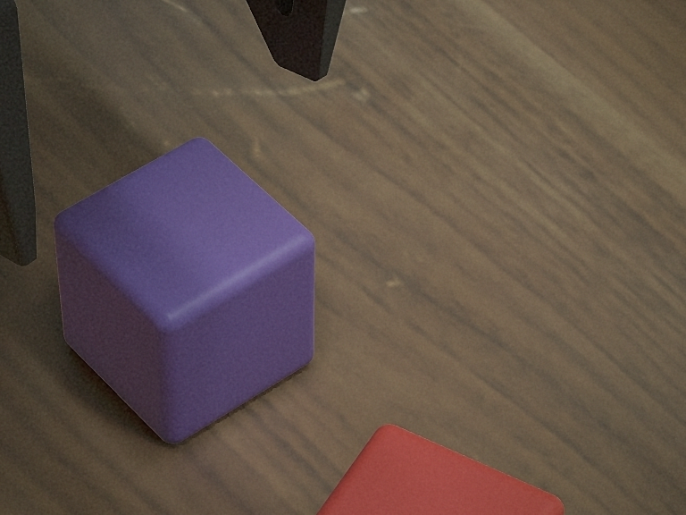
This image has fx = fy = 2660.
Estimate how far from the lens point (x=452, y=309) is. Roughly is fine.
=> Approximately 61 centimetres.
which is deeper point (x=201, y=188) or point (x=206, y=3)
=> Point (x=206, y=3).
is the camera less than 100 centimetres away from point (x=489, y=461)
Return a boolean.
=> True
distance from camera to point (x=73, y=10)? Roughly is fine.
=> Approximately 67 centimetres.
